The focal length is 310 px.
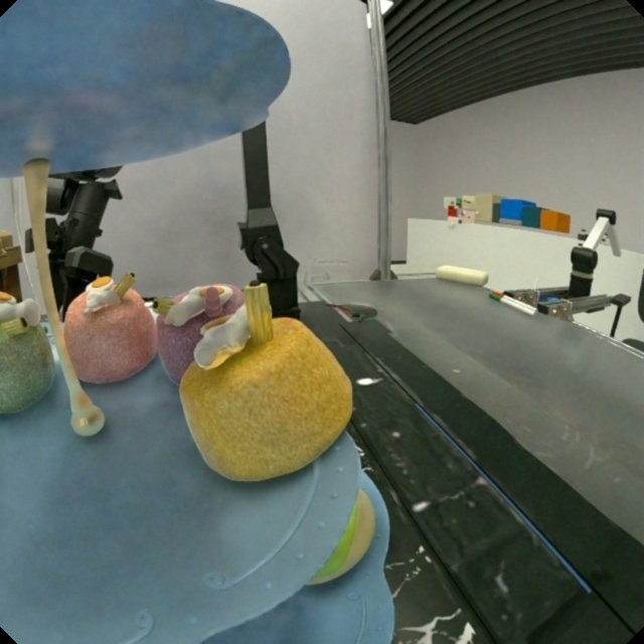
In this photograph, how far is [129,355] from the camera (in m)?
0.13

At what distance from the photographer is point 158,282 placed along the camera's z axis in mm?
678

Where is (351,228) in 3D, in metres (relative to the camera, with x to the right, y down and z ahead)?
(0.077, -0.241, 0.765)

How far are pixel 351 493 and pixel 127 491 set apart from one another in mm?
69

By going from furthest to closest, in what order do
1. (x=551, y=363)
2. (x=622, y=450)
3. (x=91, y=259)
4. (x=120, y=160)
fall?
(x=551, y=363) → (x=91, y=259) → (x=622, y=450) → (x=120, y=160)

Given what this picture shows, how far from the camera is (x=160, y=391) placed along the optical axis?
0.12m

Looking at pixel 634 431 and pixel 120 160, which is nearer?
pixel 120 160

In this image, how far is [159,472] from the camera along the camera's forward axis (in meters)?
0.08

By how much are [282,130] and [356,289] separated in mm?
422

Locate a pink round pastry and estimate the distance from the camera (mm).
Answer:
(120,316), 123 mm

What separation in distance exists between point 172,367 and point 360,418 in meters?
0.19

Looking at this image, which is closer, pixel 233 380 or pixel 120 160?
pixel 233 380

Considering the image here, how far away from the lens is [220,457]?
7.3cm

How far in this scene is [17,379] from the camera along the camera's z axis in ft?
0.27

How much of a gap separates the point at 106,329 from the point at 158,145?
0.276 ft

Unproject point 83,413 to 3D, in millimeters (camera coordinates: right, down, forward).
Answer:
(-88, 34, 85)

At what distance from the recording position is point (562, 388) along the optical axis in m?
0.27

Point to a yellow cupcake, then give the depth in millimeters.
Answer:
(296,397), 74 millimeters

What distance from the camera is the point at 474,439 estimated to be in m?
0.22
